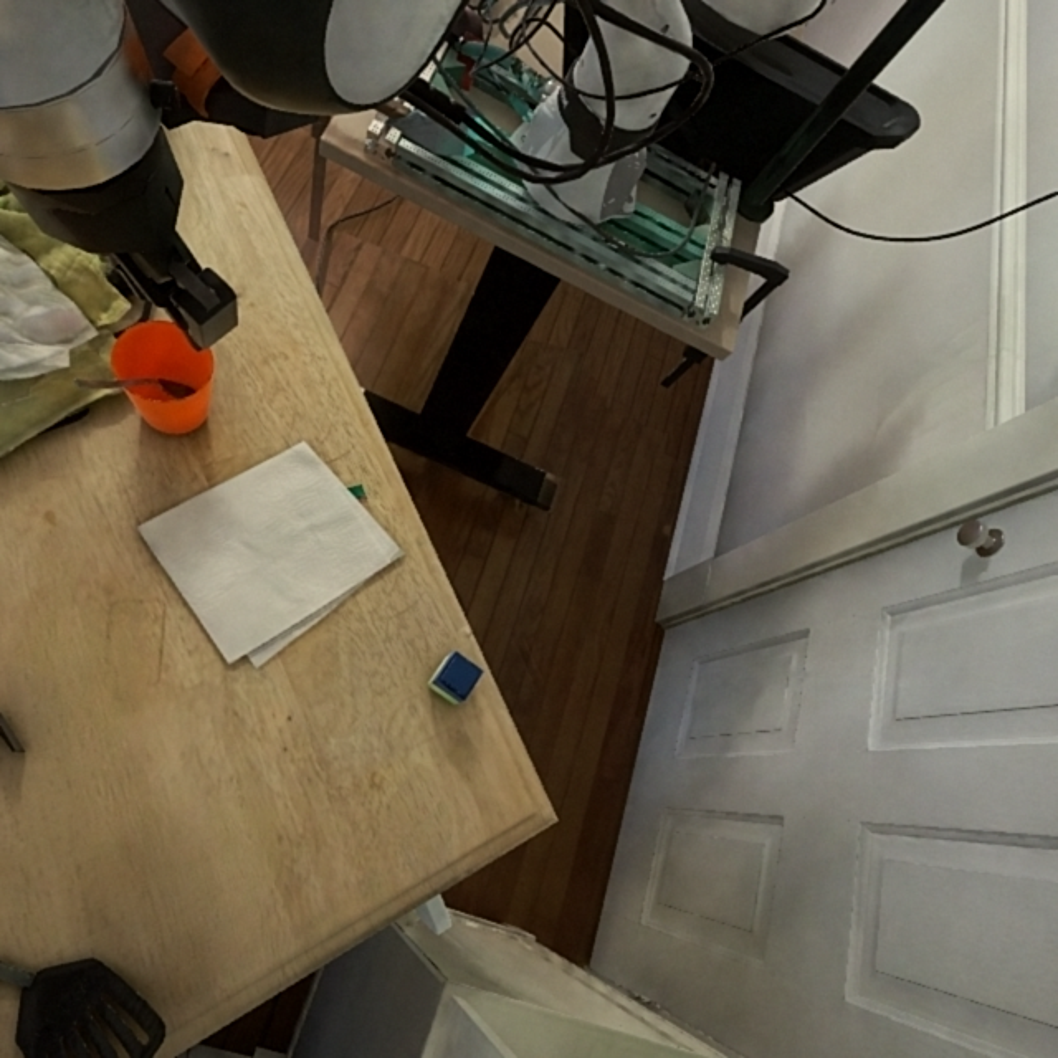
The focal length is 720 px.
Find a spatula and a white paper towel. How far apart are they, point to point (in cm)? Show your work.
Spatula: pixel (47, 992), depth ≈ 50.9 cm
White paper towel: pixel (323, 544), depth ≈ 67.1 cm
Gap in the image plane ≈ 34.9 cm
Depth gap = 67.1 - 50.9 = 16.2 cm
Total distance = sqrt(gap in the image plane^2 + depth gap^2) = sqrt(34.9^2 + 16.2^2) = 38.5 cm
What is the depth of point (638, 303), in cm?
99.3
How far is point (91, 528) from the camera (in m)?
0.613
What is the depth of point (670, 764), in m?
1.532
